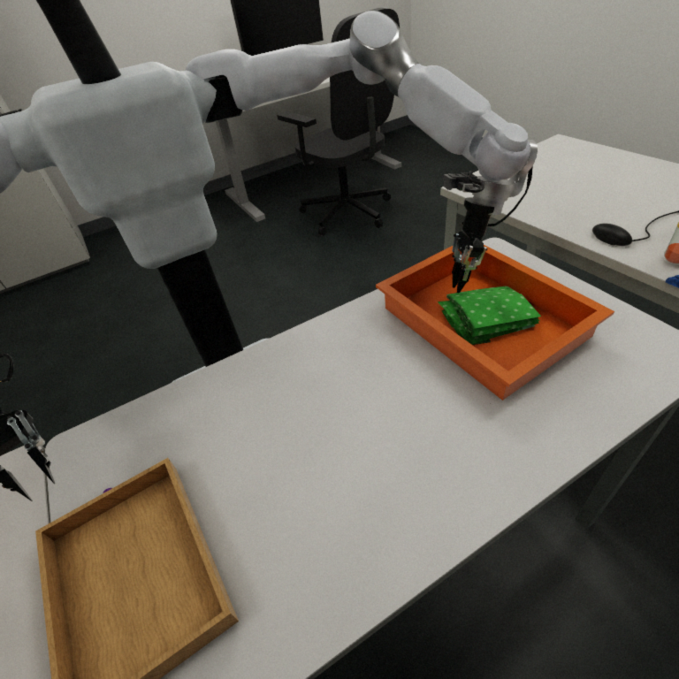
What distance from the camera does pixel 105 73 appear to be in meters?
0.800

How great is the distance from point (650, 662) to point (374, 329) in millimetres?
1098

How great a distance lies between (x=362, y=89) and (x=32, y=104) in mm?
1809

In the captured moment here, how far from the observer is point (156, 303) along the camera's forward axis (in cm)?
241.0

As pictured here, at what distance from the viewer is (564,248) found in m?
1.142

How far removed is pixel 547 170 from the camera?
1.396 m

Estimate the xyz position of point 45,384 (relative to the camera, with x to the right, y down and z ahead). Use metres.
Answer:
(-1.398, 0.212, 2.036)

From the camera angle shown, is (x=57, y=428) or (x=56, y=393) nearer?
(x=57, y=428)

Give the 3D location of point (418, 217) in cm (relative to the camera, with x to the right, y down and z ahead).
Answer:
(51.5, -79.2, 278.8)

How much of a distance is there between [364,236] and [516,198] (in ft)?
4.839

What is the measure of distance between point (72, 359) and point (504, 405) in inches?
83.94

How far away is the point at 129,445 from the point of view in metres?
0.807

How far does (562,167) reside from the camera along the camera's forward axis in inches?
55.03

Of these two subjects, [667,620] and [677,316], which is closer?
[667,620]

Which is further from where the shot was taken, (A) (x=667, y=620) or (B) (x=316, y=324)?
(A) (x=667, y=620)

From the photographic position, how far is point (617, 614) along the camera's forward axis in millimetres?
1156

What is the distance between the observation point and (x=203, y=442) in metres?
0.794
